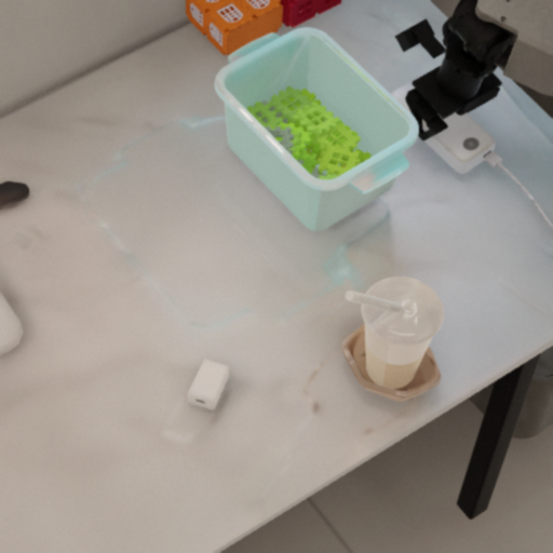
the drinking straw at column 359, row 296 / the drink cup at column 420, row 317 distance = 0.4 feet
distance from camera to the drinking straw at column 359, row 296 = 5.6 feet
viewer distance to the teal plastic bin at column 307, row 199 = 6.5 feet
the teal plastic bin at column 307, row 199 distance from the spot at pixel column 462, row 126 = 0.9 feet
